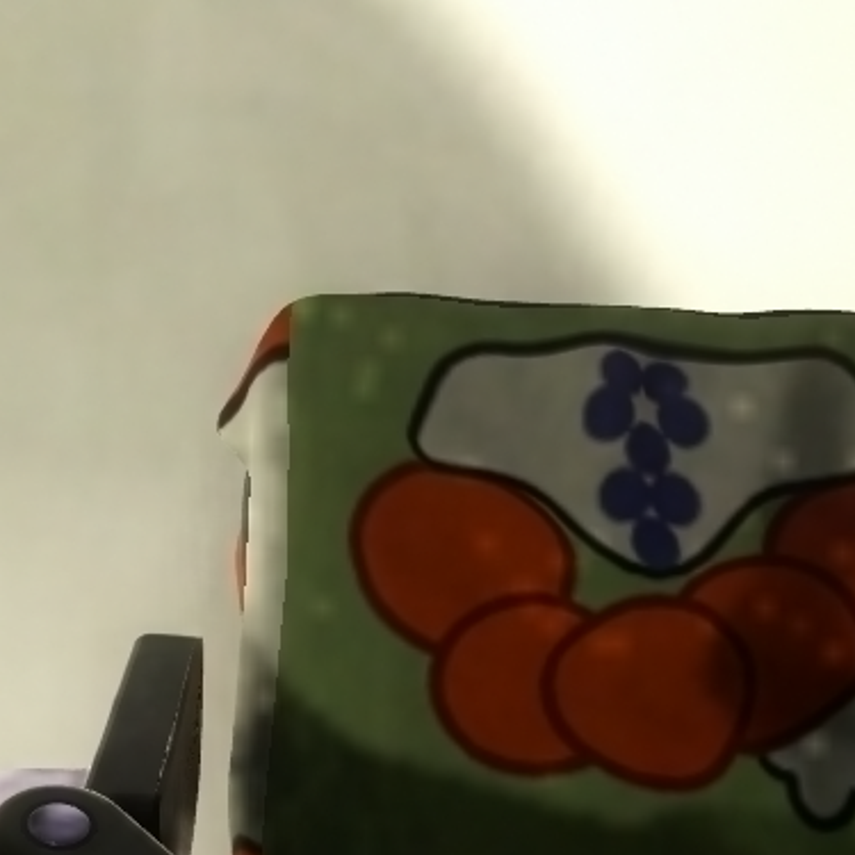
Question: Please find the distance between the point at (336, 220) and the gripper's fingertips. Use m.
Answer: 0.115 metres

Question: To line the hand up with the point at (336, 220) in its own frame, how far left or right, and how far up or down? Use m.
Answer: 0.031 metres to the left, 0.035 metres up

